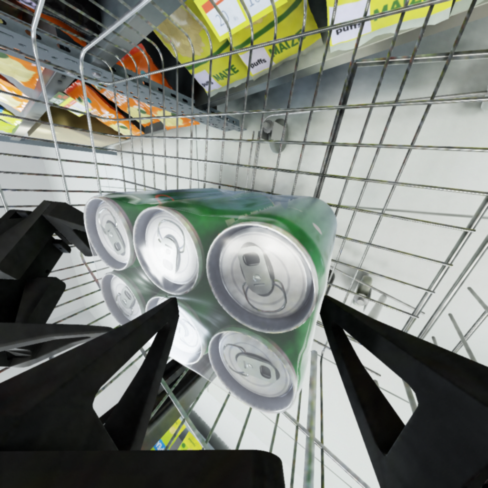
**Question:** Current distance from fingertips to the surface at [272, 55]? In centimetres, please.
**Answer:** 22.1 cm.

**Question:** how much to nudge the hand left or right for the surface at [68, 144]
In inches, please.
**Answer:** 10.0 in left.

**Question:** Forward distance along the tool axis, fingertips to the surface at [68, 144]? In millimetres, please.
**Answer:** 208 mm.

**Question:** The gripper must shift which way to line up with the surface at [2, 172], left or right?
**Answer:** Left.

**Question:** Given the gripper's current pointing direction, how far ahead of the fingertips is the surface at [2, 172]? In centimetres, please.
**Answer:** 15.8 cm.

